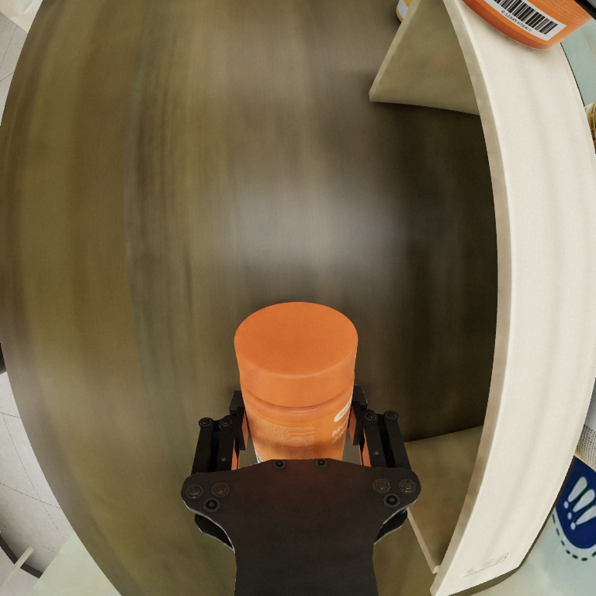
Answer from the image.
* **camera range gap the surface at [164, 19] over the surface at [552, 397]:** 8.8 cm
* **measured distance the surface at [219, 149] to the surface at [552, 397]:** 21.6 cm
* **distance camera to the surface at [219, 149]:** 17.9 cm
* **estimated depth of the surface at [55, 473]:** 21.0 cm
* **depth to the surface at [358, 502]:** 9.0 cm
